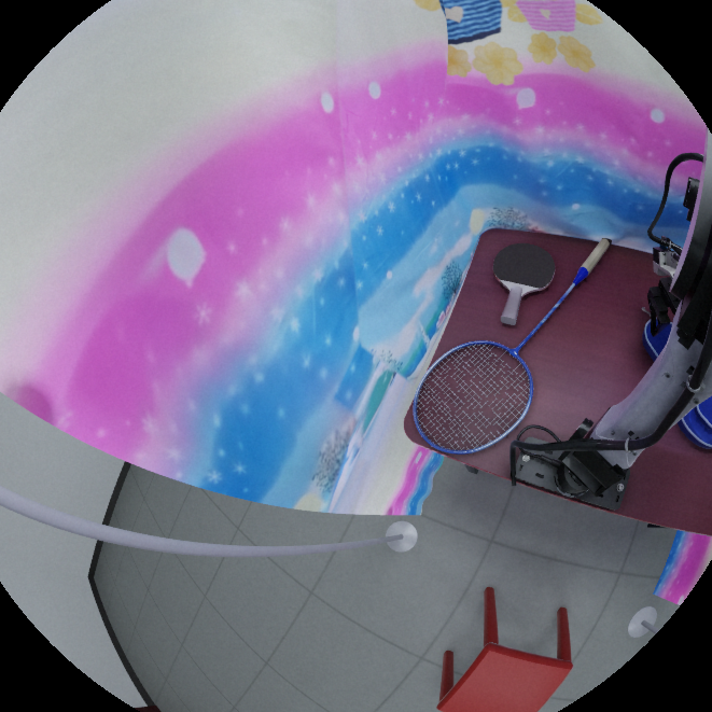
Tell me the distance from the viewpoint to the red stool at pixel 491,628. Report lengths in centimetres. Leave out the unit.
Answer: 48.9
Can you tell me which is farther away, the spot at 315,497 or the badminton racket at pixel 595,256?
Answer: badminton racket at pixel 595,256
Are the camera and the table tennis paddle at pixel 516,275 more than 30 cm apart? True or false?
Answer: true
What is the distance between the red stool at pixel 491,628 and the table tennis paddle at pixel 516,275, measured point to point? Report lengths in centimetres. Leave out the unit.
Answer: 94.2
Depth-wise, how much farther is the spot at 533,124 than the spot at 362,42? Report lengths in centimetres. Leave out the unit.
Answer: 10.9
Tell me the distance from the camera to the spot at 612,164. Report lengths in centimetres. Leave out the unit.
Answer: 30.5
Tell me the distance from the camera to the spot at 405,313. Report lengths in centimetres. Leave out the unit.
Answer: 52.3
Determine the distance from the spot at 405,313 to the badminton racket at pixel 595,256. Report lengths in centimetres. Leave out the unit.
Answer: 47.7
